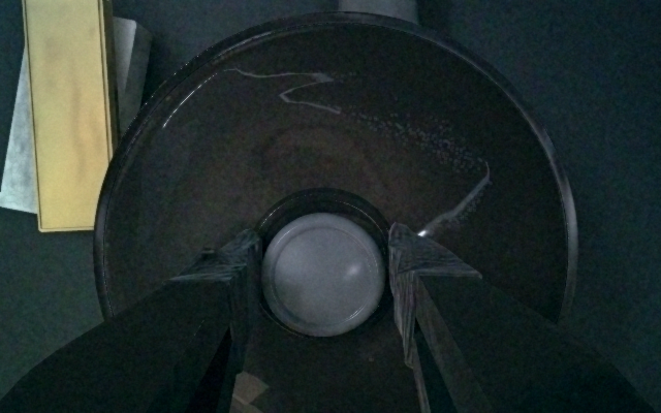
Could you check if point 19,136 is closer to the camera than 10 centimetres?
=> no
Give the depth of point 623,378 relative to the camera. Answer in cm. Reply in plain English.
=> About 8.6 centimetres.
Is point 314,232 more distant from the camera than 30 centimetres?
=> no
Is point 339,227 less than 8 centimetres out from the lens?
=> no
Work out how far point 339,227 is from point 623,378. Answer in cm. Reply in plain English.
=> roughly 7.0 centimetres
I need to know which is nearer the camera, point 630,92 or point 94,69. Reply in plain English.
=> Point 94,69 is in front.
